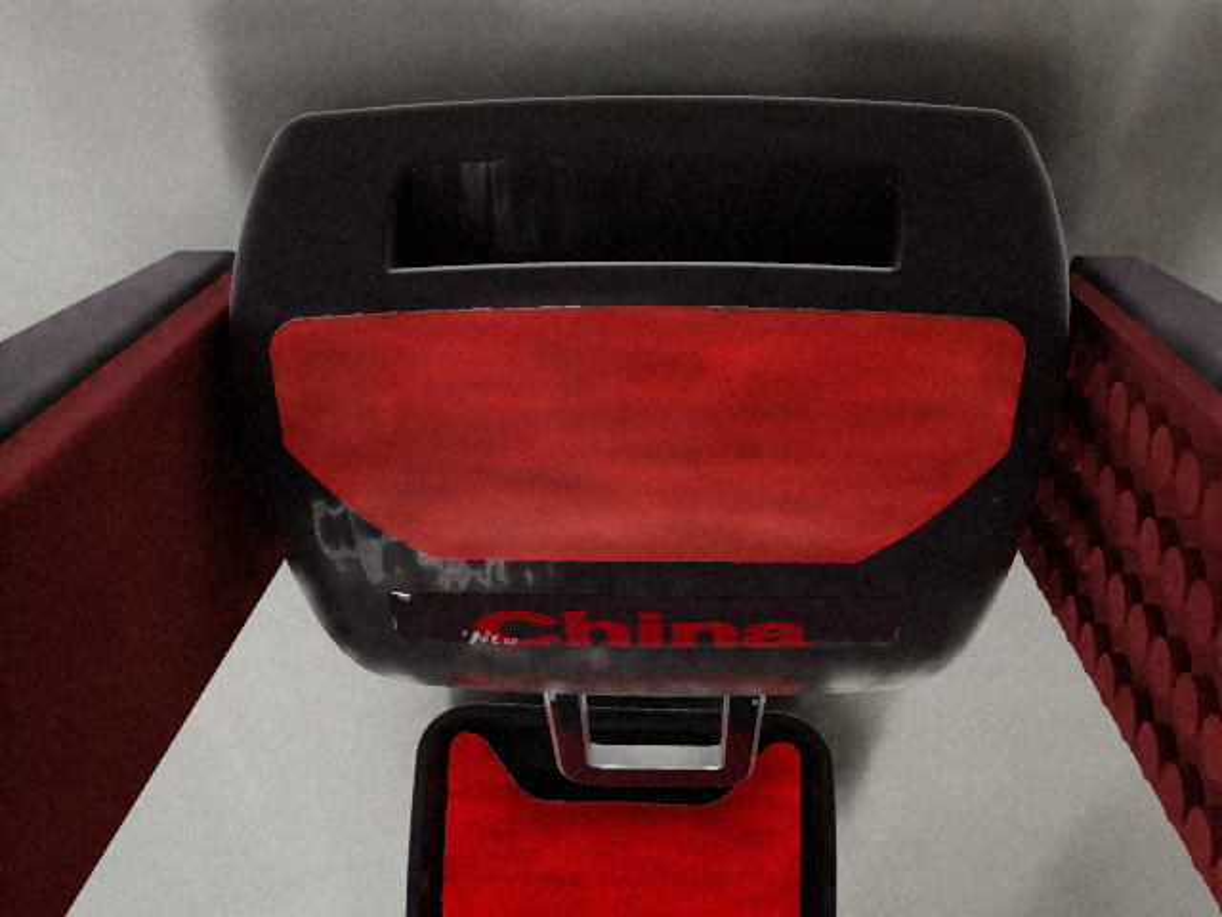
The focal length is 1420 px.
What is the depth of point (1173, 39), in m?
0.10
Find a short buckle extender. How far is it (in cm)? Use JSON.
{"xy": [529, 447], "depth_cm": 8.3}
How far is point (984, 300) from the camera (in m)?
0.08
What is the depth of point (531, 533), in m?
0.09
